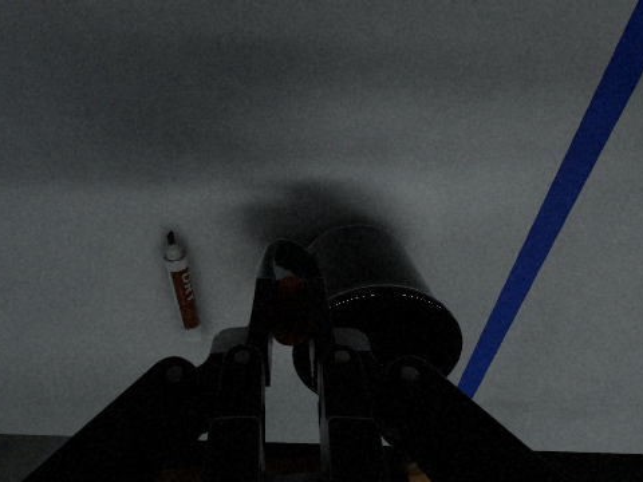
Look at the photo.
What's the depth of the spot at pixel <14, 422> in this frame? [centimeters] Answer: 36.3 centimeters or so.
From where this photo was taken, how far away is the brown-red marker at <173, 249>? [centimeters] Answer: It's roughly 24.4 centimeters from the lens.
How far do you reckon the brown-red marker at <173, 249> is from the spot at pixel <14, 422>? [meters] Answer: 0.365 meters
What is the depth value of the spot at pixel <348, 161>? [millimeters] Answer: Roughly 236 millimeters from the viewpoint.
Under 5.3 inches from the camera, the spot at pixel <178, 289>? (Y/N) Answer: N.
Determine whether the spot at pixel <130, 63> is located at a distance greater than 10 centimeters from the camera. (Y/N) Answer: Y.
